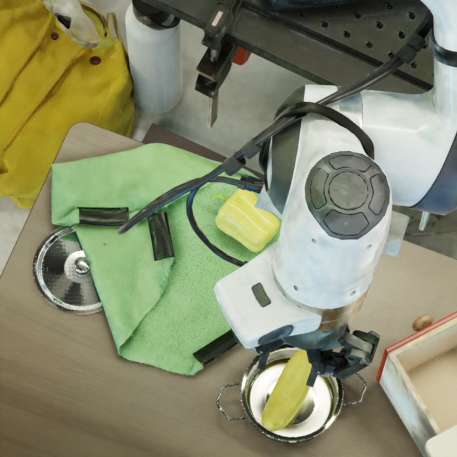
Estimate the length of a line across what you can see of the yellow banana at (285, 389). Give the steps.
Real span ~ 3.1 cm
Edge pixels: (275, 384), (304, 399)
Span in pixels = sqrt((304 - 275)**2 + (399 - 384)**2) = 33 px
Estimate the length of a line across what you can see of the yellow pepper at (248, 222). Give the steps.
Real span ~ 7.0 cm
Edge pixels: (218, 192), (267, 242)
Span in pixels = sqrt((267 - 218)**2 + (242 - 192)**2) = 70 px
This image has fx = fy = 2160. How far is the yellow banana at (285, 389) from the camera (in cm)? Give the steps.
Distance = focal length * real span / span in pixels = 2160 * 3.1 / 33 = 202.9 cm
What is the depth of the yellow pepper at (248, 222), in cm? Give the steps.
Distance = focal length * real span / span in pixels = 2160 * 7.0 / 70 = 216.0 cm
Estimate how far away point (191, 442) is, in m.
2.086
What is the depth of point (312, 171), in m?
1.725
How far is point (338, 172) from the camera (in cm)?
172.4
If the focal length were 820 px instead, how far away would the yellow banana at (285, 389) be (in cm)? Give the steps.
Distance = focal length * real span / span in pixels = 820 * 3.1 / 33 = 77.0 cm
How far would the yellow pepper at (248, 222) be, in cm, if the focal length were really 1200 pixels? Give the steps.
Distance = focal length * real span / span in pixels = 1200 * 7.0 / 70 = 120.0 cm
